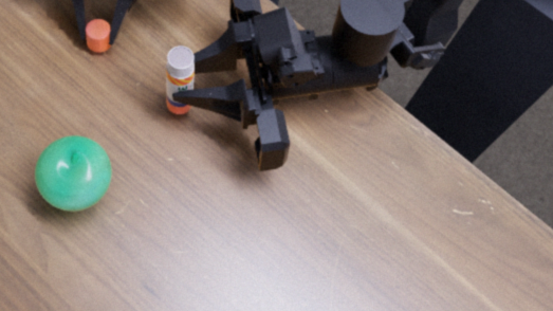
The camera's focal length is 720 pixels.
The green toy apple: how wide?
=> about 6.8 cm
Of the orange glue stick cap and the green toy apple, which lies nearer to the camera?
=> the green toy apple
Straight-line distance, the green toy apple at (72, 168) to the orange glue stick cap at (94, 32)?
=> about 17.3 cm
